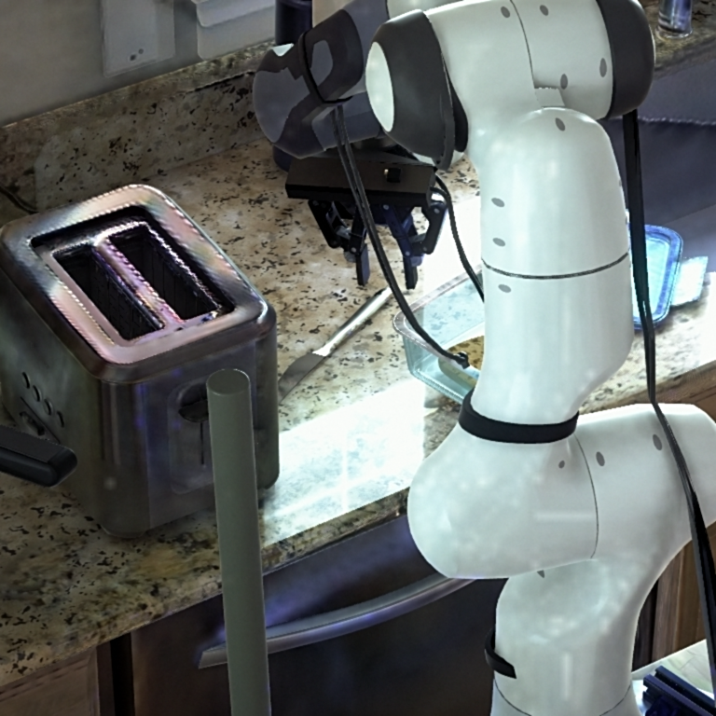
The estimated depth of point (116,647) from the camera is 8.4 ft.
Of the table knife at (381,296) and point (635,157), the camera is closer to point (635,157).
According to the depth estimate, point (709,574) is 6.9 ft from the camera.
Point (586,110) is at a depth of 6.8 ft.
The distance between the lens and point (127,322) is 8.5 ft.
